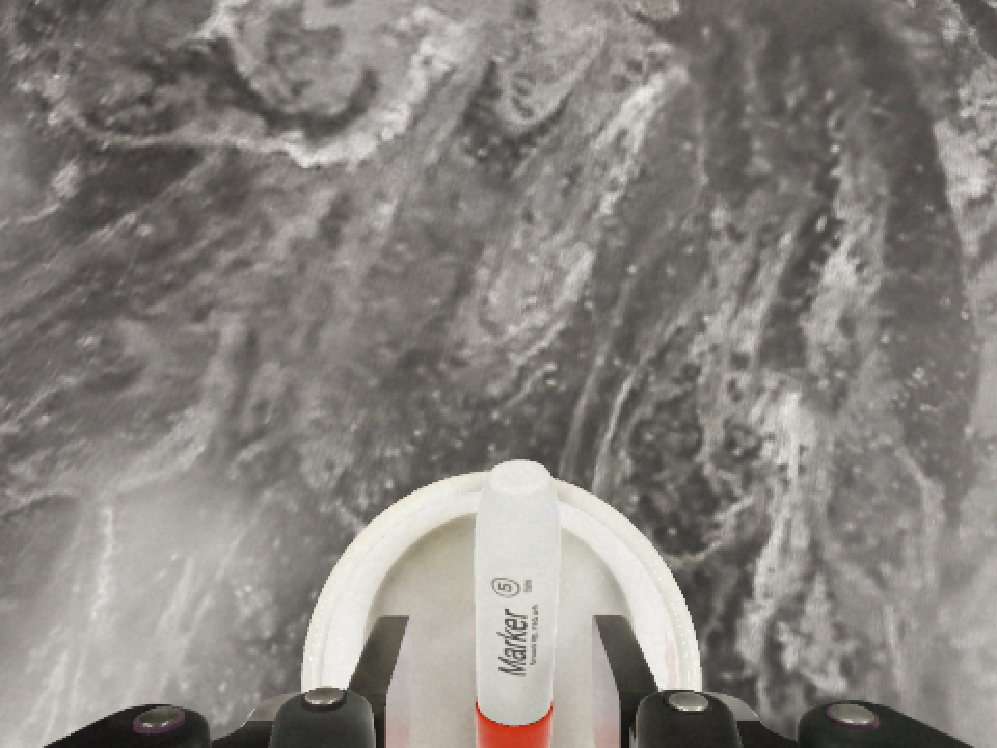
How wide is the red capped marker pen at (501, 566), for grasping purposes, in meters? Around 0.020 m, I'd say.
